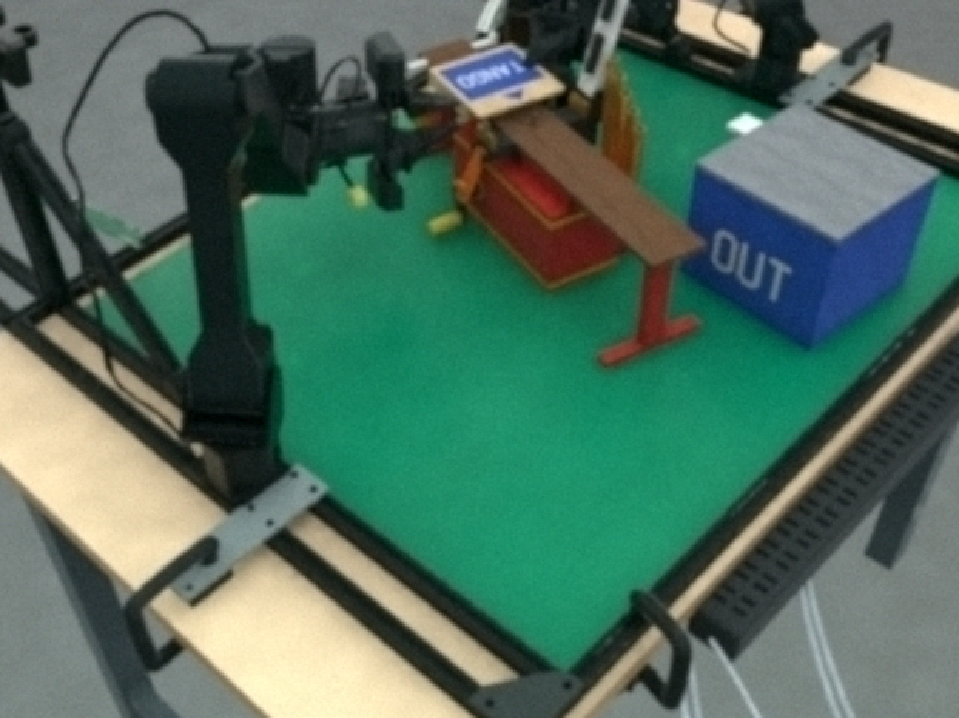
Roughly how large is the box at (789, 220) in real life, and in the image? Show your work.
Actual span ≈ 25.8 cm
Edge pixels: (694, 175), (906, 276)
Span in pixels = √((906 − 694)² + (276 − 175)²) = 235 px
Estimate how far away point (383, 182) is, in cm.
126.9
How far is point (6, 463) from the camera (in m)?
1.190
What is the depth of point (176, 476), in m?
1.161
